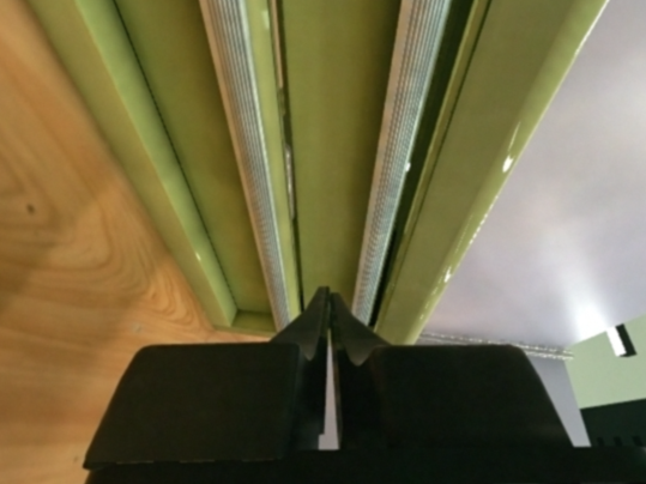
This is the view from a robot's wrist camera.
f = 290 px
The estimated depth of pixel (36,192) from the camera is 112 mm.
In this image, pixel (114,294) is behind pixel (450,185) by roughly 28 mm.
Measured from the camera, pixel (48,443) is 124 mm away.
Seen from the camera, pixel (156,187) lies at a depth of 155 mm.
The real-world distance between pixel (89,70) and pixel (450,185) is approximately 149 mm.
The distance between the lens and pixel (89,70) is 117 mm.
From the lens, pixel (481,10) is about 86 mm away.
